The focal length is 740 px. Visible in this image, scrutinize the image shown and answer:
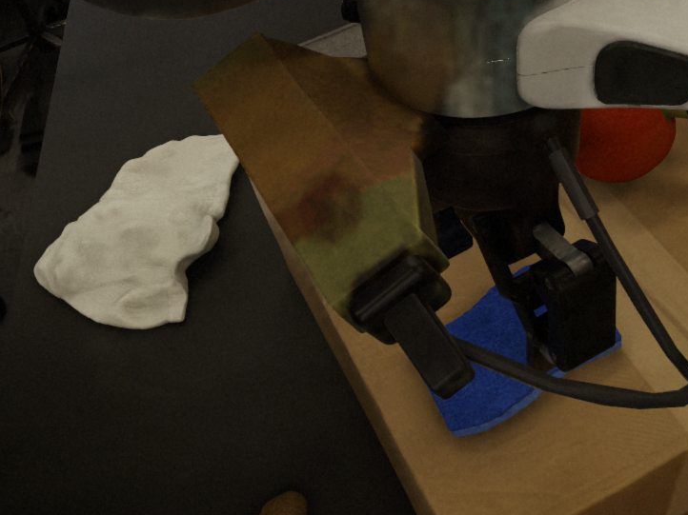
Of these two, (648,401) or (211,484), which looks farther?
(211,484)

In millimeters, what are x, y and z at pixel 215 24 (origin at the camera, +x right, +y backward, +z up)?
(-213, -1245, 390)

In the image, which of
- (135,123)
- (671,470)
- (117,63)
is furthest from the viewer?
(117,63)

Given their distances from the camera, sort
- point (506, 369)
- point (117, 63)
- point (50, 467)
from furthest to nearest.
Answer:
point (117, 63) → point (50, 467) → point (506, 369)

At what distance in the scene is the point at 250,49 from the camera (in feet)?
0.955

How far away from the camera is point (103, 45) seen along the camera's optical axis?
1273 mm

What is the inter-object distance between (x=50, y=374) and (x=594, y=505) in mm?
656

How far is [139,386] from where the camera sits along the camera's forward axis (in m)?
0.811

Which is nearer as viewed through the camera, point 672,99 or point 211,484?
point 672,99

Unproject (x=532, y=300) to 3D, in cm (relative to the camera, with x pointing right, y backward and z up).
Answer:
(8.7, -33.7, -2.0)

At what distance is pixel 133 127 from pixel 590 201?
0.958m

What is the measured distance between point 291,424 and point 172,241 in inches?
11.66

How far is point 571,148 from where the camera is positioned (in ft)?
0.932

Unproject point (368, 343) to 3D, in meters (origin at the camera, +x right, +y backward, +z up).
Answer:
(0.016, -0.467, -0.054)

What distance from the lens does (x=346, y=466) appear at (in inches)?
27.58

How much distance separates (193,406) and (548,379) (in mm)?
622

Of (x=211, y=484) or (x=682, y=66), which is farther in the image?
(x=211, y=484)

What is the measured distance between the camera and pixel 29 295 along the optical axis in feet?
3.063

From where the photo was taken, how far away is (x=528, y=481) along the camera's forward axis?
0.390 meters

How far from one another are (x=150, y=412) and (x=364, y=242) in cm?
62.7

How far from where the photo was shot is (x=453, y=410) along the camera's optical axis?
1.347ft

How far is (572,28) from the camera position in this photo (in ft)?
0.706

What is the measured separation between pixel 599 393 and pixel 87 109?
1.093 meters
